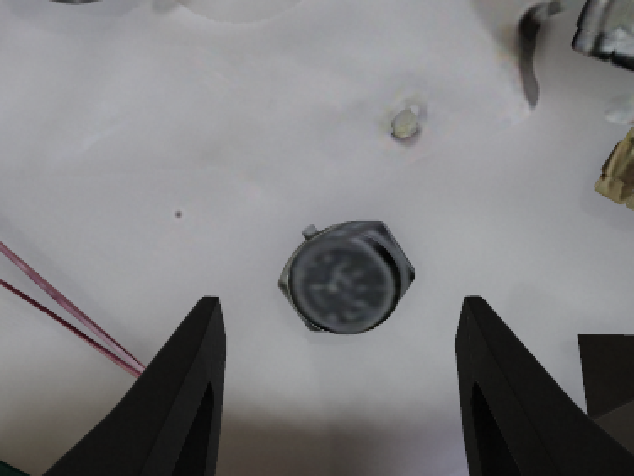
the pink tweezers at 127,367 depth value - 15 centimeters
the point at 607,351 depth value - 15 centimeters
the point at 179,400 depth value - 9 centimeters
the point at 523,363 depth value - 9 centimeters
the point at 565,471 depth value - 7 centimeters
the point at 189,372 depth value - 9 centimeters
